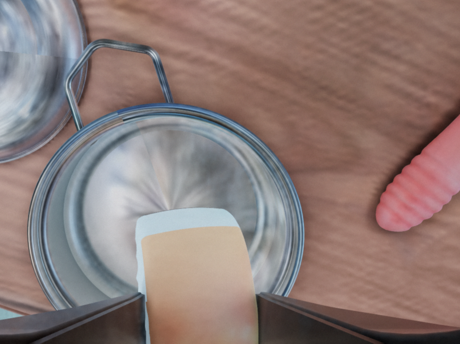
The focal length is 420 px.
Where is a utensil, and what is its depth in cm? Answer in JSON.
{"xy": [414, 192], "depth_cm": 16.6}
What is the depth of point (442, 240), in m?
0.186
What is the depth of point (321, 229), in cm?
18.4
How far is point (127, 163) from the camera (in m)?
0.176
